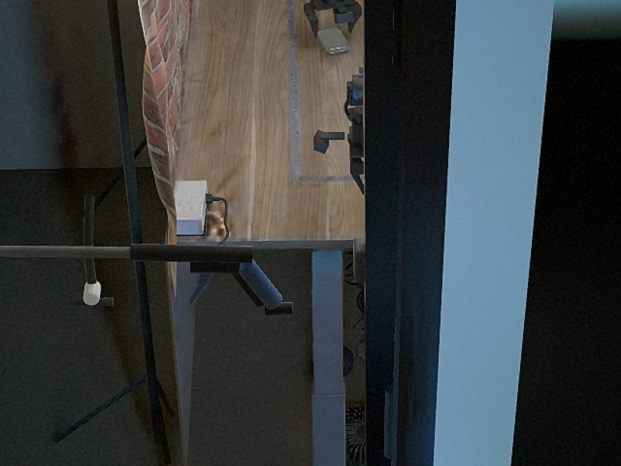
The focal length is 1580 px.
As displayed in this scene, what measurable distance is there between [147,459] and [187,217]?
0.944 meters

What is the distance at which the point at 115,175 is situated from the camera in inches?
189.85

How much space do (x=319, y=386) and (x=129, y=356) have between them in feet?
2.850

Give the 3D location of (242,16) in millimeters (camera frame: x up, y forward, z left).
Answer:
(566, 4117, 178)

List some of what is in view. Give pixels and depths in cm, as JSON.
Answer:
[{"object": "white power outlet box", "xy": [194, 210], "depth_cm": 339.7}, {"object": "tin", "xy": [336, 41], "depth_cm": 397.2}]

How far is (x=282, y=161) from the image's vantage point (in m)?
3.610

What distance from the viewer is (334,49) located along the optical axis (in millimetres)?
3946

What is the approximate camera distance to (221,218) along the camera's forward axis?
344.7 centimetres

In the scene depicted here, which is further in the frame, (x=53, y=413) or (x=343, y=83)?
(x=53, y=413)

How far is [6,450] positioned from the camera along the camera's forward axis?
13.471ft

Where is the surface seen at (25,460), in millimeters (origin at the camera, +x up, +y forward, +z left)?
(-588, 4078, 736)

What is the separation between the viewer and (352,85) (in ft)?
9.999

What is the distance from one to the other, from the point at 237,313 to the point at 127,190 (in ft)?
3.612

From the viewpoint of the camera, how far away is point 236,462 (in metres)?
4.062

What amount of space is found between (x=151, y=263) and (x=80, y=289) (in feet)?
0.760

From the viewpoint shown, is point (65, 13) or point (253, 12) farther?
point (65, 13)

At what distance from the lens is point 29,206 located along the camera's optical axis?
193.77 inches

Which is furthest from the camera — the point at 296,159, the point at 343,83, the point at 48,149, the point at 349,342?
the point at 48,149
